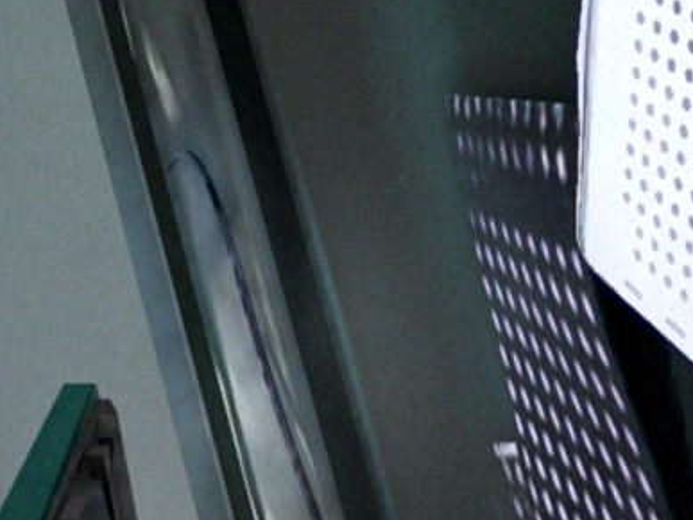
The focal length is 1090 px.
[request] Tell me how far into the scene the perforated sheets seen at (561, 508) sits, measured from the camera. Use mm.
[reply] 386mm.
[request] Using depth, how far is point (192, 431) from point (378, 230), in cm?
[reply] 121.7cm.
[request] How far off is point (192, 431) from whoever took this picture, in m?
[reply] 1.692m.
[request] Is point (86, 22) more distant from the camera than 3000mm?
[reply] No.
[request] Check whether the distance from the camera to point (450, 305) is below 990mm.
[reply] Yes.
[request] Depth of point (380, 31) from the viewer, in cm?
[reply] 46.3cm.
